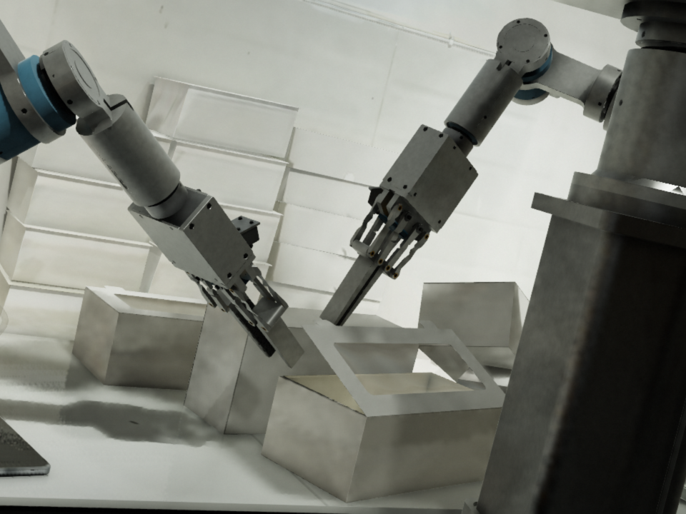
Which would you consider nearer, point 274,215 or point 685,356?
point 685,356

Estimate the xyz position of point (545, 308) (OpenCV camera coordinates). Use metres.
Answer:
(0.166, 0.042, 0.842)

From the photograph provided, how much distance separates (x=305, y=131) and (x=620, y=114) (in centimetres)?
65.7

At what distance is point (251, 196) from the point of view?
137.1cm

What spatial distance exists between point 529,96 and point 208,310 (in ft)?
1.433

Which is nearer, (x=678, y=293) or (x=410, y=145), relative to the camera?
(x=678, y=293)

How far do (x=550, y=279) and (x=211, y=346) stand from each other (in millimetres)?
417

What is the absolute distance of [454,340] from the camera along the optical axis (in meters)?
1.179

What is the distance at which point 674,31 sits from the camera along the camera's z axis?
2.554 ft

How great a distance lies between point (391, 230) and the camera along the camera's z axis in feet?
3.636

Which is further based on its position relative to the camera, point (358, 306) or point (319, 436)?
point (358, 306)

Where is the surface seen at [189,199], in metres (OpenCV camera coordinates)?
(-0.129, -0.049, 0.865)

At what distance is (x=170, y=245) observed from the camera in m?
0.900

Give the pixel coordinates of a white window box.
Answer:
(424, 420)

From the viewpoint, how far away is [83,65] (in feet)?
2.584

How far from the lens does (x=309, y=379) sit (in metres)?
1.061

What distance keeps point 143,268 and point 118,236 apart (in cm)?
5.1

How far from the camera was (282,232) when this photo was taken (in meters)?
1.419
